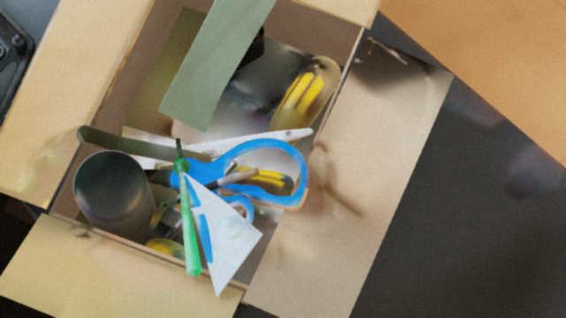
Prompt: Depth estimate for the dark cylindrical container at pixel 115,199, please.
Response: 55.9 cm

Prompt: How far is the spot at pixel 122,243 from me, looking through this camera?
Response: 58.0 cm

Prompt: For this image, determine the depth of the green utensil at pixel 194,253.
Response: 56.7 cm

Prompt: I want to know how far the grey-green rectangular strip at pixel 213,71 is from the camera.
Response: 63.8 cm

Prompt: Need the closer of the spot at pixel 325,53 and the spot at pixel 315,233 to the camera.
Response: the spot at pixel 315,233

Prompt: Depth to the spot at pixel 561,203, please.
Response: 71.1 cm

